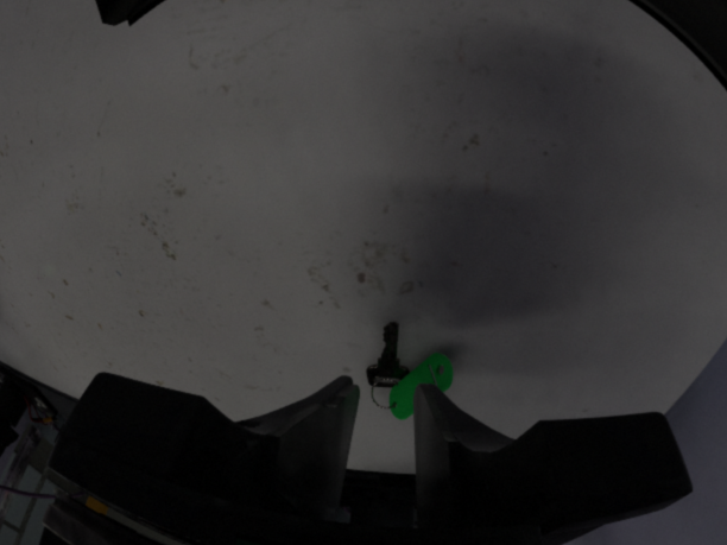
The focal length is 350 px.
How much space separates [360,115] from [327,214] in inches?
1.67

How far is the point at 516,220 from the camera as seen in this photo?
130 millimetres

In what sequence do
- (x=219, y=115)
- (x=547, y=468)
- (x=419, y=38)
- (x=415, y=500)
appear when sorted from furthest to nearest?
(x=415, y=500) > (x=219, y=115) > (x=419, y=38) > (x=547, y=468)

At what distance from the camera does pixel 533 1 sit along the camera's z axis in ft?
0.27

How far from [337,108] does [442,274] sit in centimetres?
8.2

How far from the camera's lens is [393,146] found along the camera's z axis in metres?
0.12

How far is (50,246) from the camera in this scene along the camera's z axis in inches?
6.82

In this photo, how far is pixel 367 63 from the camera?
0.342 ft

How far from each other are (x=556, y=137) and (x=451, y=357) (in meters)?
0.12

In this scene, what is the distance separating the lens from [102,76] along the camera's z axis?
0.362ft

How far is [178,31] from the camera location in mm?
100

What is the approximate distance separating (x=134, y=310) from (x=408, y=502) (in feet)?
0.93

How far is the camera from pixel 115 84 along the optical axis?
0.11m

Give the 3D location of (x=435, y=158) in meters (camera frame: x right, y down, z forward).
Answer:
(0.026, -0.042, 0.121)

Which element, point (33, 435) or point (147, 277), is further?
point (33, 435)

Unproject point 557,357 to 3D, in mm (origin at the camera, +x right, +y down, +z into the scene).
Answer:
(109, 48, 172)

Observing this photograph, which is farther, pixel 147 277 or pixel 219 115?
pixel 147 277
